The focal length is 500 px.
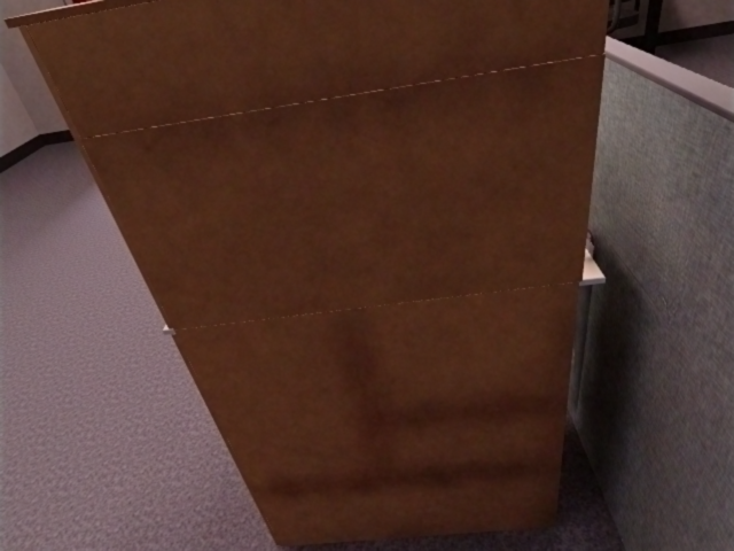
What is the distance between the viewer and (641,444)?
0.85 m

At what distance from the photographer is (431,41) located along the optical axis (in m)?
0.53

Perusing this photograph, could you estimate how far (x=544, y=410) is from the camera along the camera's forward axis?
84.6cm

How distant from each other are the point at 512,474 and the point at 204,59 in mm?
869

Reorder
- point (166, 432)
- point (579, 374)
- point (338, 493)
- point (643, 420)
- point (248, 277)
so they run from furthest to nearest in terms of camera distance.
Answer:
point (166, 432) → point (579, 374) → point (338, 493) → point (643, 420) → point (248, 277)

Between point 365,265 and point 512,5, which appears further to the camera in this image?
point 365,265

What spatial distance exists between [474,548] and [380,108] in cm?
92.3

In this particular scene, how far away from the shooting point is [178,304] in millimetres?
728

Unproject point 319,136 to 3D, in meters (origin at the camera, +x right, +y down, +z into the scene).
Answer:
(-0.056, -0.164, 0.584)

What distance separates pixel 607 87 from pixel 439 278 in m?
0.44

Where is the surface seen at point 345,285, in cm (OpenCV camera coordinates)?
(-3.0, 1.4, 70.4)

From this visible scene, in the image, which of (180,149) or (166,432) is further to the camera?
(166,432)

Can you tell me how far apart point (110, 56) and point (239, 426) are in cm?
61.2

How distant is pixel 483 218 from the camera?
642 mm

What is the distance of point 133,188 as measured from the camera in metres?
0.62

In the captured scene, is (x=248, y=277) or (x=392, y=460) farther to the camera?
(x=392, y=460)

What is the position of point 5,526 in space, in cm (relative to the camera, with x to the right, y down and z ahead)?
(-92.6, 64.1, 126.7)

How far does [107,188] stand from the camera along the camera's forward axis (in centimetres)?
62.5

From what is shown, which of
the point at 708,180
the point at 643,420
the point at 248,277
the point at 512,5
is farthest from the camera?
the point at 643,420

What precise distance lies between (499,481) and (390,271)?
538 mm

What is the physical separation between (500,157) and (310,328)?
1.202 ft

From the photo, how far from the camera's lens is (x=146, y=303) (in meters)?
2.04

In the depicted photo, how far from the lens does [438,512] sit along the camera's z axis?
102.5 centimetres
